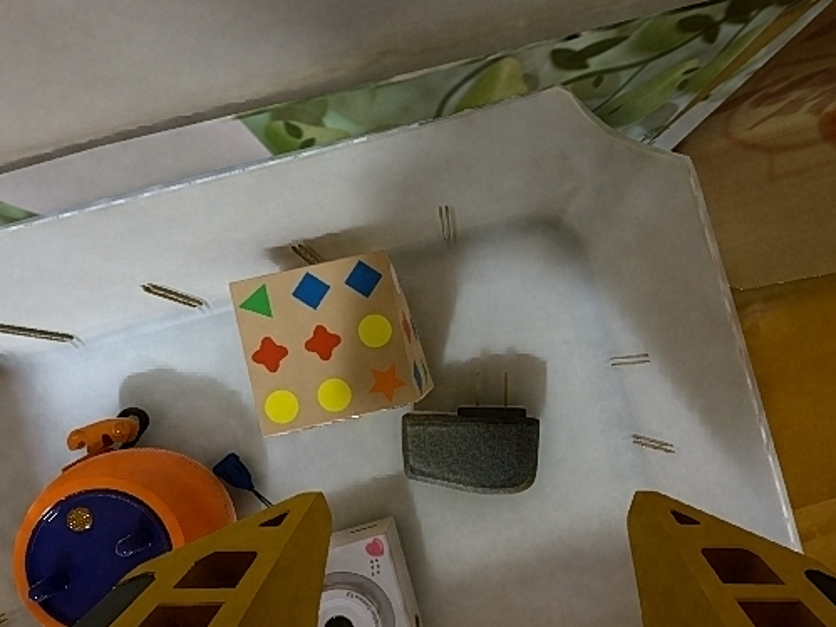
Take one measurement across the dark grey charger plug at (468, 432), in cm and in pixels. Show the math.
Physical size ~ 5.9 cm
Edges: (402, 432), (539, 432)
Apparent size = 539 - 402 = 137 px
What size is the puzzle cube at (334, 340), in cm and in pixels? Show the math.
Physical size ~ 6.0 cm
Edges: (246, 361), (413, 323)
Apparent size = sqrt((413 - 246)**2 + (361 - 323)**2) = 171 px
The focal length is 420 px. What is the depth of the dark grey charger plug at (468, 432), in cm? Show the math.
Depth = focal length * physical size / apparent size = 420 * 5.9 / 137 = 18.1 cm
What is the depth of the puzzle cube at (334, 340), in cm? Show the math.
Depth = focal length * physical size / apparent size = 420 * 6.0 / 171 = 14.7 cm
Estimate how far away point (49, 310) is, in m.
0.164
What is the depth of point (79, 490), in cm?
16.2
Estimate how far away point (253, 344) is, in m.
0.147
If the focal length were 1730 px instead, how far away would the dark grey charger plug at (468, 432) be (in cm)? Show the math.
Depth = focal length * physical size / apparent size = 1730 * 5.9 / 137 = 74.5 cm
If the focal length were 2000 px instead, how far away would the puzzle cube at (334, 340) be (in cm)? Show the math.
Depth = focal length * physical size / apparent size = 2000 * 6.0 / 171 = 70.2 cm
